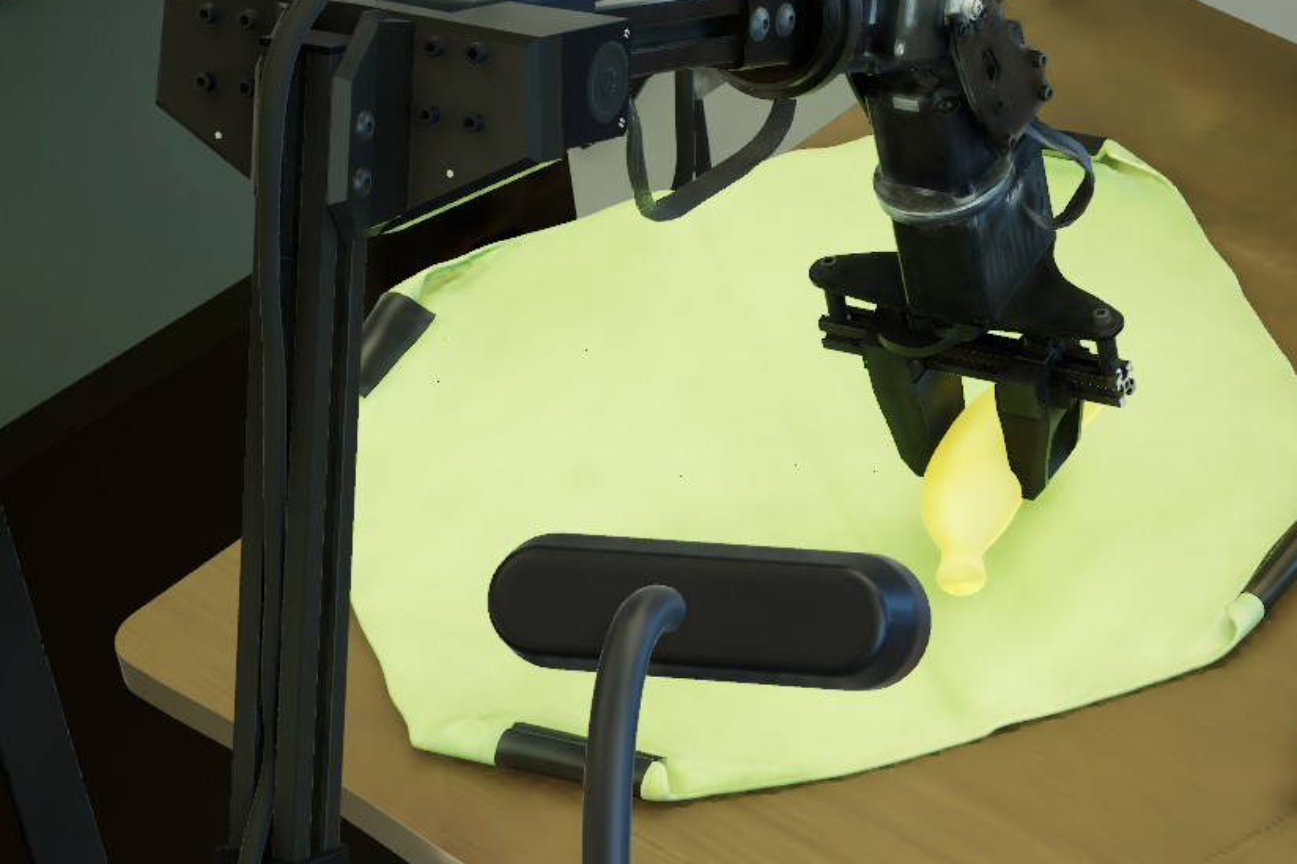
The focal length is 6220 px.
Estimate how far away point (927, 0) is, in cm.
172.2
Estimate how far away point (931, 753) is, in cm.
179.9
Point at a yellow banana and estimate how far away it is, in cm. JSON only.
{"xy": [986, 501], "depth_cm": 182.4}
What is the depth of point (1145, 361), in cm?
192.3
